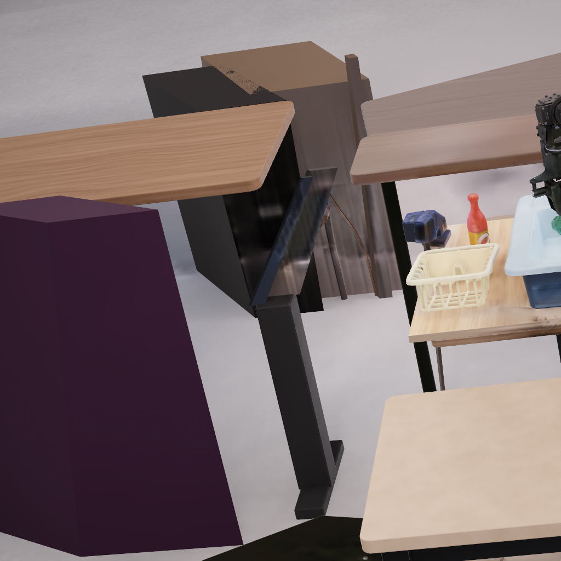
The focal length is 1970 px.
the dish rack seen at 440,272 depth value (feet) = 10.4
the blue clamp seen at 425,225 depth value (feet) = 10.6
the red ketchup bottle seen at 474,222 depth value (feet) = 10.5
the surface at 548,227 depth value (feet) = 10.4
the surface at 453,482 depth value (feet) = 8.8
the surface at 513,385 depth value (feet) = 9.5
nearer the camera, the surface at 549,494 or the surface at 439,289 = surface at 549,494
